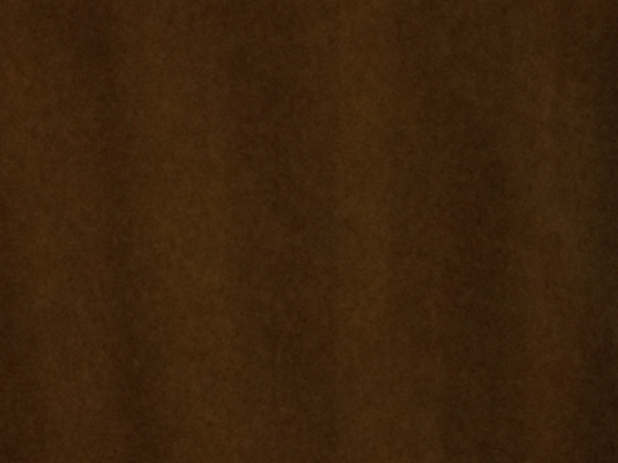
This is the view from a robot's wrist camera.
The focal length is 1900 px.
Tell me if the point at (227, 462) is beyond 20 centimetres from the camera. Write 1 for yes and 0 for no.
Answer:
1
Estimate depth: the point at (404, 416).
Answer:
Its depth is about 36.5 centimetres.
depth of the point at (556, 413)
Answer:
Its depth is about 36.0 centimetres.
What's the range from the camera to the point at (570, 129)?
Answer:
Close to 33.6 centimetres.
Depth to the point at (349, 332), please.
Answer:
35.9 centimetres, roughly.
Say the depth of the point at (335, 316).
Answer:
Roughly 35.8 centimetres from the viewpoint.
